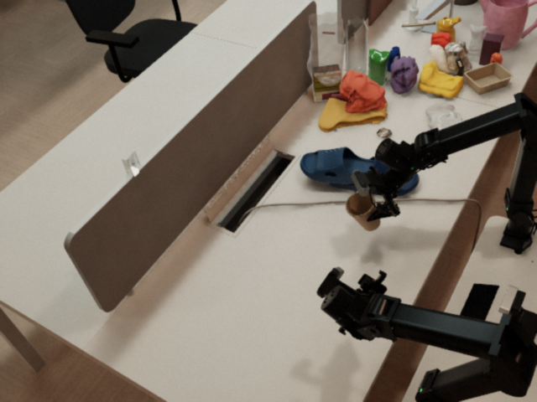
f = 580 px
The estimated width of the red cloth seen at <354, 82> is 16 cm.
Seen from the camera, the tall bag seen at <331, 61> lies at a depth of 201 cm.
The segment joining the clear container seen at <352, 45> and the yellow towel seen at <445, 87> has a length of 36 cm.
